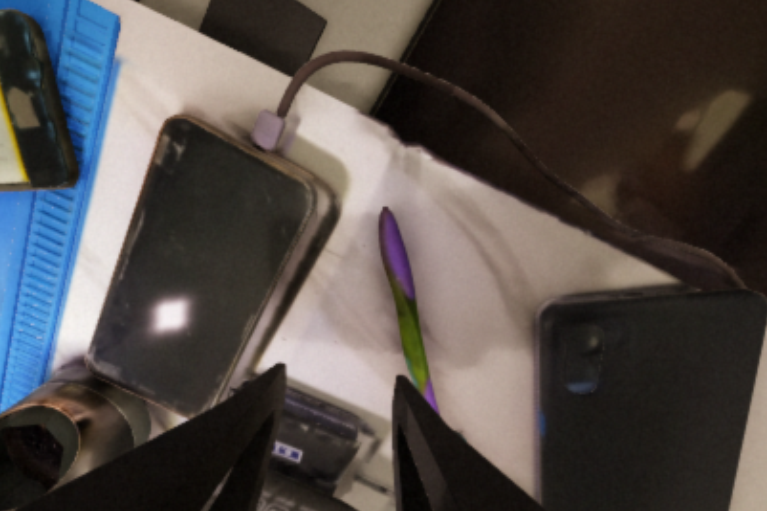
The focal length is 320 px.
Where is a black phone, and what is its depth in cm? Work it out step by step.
Location: (199, 305)
Endpoints: (124, 235), (265, 306)
Span in the image = √((265 - 124)² + (306 - 235)²) = 158 px
Real span ≈ 7.6 cm
Depth = focal length × real span / span in the image = 320 × 7.6 / 158 = 15.4 cm
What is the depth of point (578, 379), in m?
0.158
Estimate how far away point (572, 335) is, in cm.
15.2
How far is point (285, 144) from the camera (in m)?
0.150
